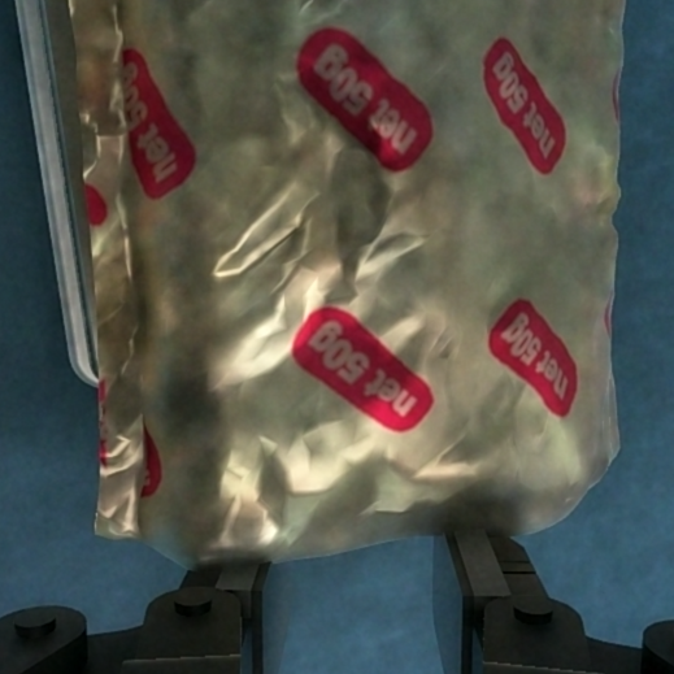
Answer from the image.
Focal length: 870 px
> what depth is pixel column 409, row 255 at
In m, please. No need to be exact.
Approximately 0.12 meters.
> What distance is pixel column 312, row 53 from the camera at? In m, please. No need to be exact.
Approximately 0.12 meters.
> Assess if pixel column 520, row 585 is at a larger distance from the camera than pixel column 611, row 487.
No.
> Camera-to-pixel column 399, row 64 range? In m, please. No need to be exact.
The depth is 0.12 meters.
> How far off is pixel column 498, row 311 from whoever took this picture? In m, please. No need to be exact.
The camera is 0.13 meters from pixel column 498, row 311.
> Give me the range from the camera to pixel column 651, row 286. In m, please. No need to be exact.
It's 0.22 meters away.
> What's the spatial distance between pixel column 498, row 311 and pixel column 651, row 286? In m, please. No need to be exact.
0.11 meters
